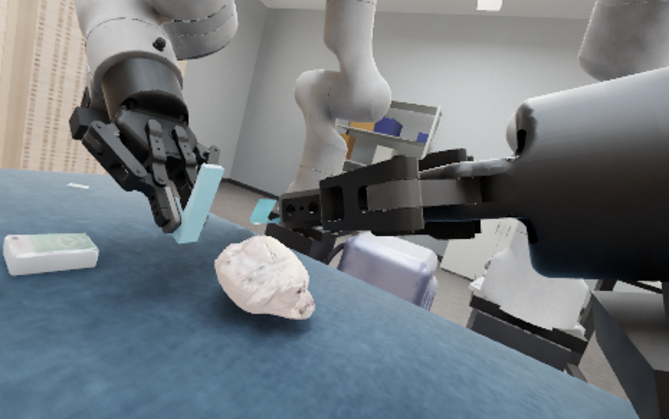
**Question:** Depth of point (492, 199) from the viewer?
**Answer:** 11.5 centimeters

**Question:** Where along the depth axis is the pale pink lumpy mass near (274, 287), counting from the camera?
**Answer:** 31.1 centimeters

**Question:** How far does the camera sit from point (646, 137)?
**Answer:** 9.8 centimeters

**Question:** What's the depth to point (148, 179)?
**Answer:** 25.6 centimeters

**Question:** Not the pixel distance, the real one: how far is the pale pink lumpy mass near (274, 287) from point (127, 66)?
**Answer:** 25.9 centimeters

**Question:** Point (384, 262) further away than point (127, 66)? Return a boolean.
**Answer:** True

**Question:** which one is more distant point (525, 329) or point (186, 30)
**Answer:** Point (525, 329)

**Question:** How far does point (492, 199) sit from point (646, 137)?
**Answer:** 4.2 centimeters

